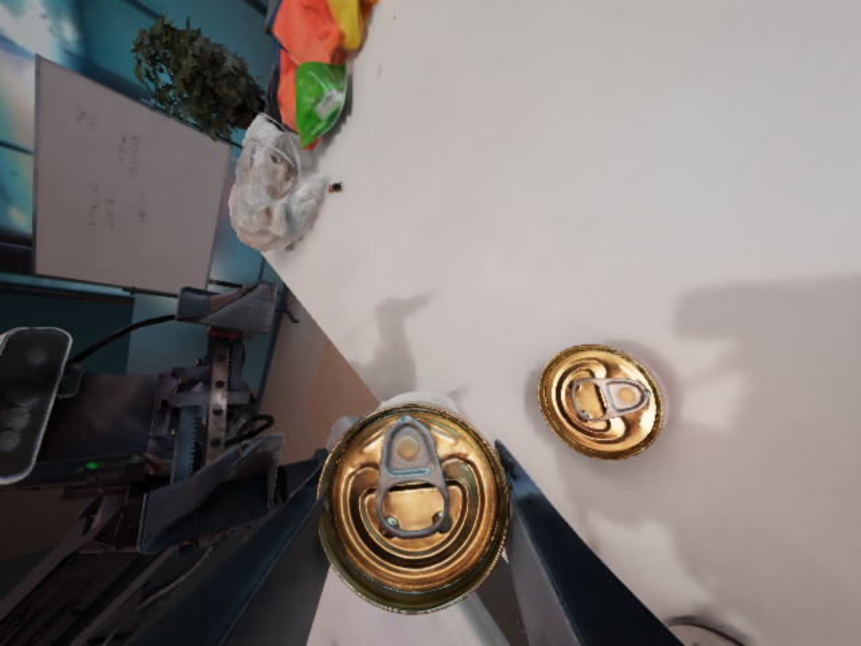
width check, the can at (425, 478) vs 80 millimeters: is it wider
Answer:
nope
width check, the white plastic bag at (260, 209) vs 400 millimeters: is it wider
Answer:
nope
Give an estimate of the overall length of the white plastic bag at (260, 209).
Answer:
~250 millimeters
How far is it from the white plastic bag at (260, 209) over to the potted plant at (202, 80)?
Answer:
~311 millimeters
